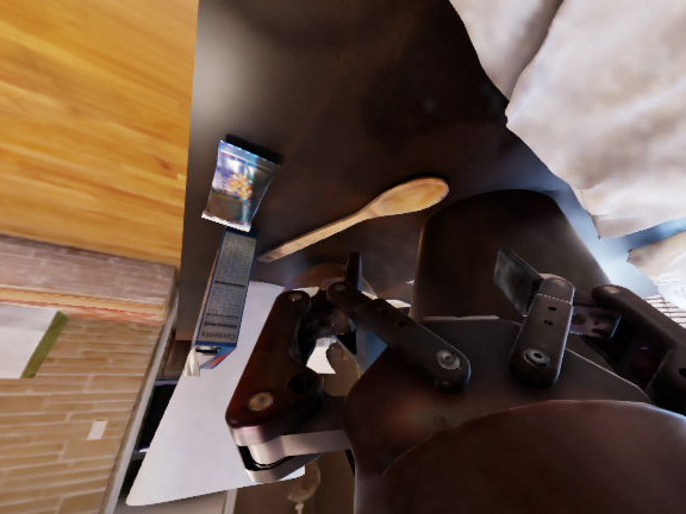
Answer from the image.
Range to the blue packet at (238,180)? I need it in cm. Its depth is about 24.6 centimetres.
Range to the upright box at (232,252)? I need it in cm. Its depth is about 33.3 centimetres.
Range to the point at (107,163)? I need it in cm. Its depth is about 140.6 centimetres.
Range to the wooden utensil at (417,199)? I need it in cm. Its depth is about 27.2 centimetres.
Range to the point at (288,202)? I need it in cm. Its depth is about 30.4 centimetres.
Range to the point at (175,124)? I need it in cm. Its depth is about 115.9 centimetres.
